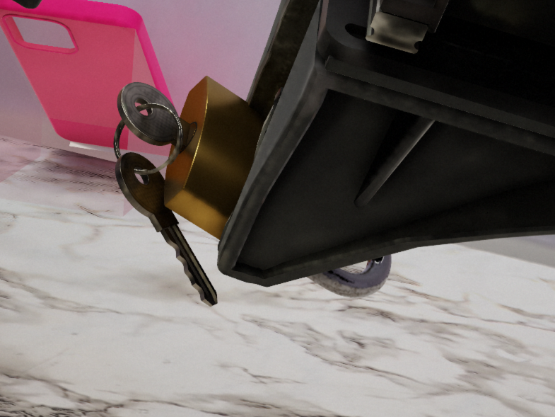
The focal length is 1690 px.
What's the distance from my viewpoint to the keys located at x=163, y=127?
Options: 35.8 cm | 24.6 cm
Answer: 35.8 cm
What's the distance from my viewpoint to the spot at x=494, y=20?
Options: 28.6 cm | 60.2 cm
Answer: 28.6 cm
What's the distance from my viewpoint to the spot at x=142, y=46?
Options: 82.7 cm | 140.0 cm | 237.0 cm | 401.2 cm
Answer: 82.7 cm
What's the distance from my viewpoint to the spot at x=441, y=54?
Options: 29.1 cm | 53.4 cm | 98.2 cm | 15.8 cm
Answer: 29.1 cm
